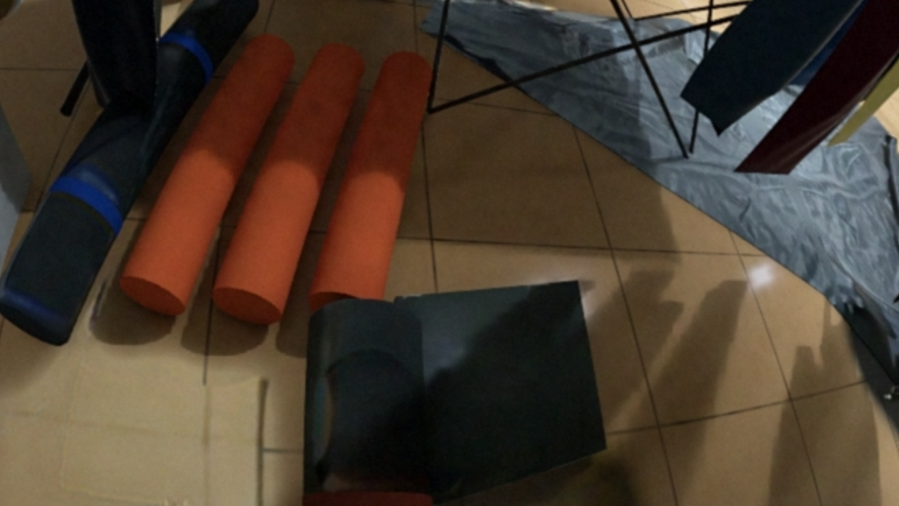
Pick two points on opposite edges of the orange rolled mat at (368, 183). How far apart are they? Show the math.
Physical size ≈ 8.4 cm
Edge pixels: (344, 176), (404, 193)
Size in pixels = sqrt((404 - 344)^2 + (193 - 176)^2) = 62 px
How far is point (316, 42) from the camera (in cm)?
94.8
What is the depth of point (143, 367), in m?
0.535
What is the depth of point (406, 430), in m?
0.497
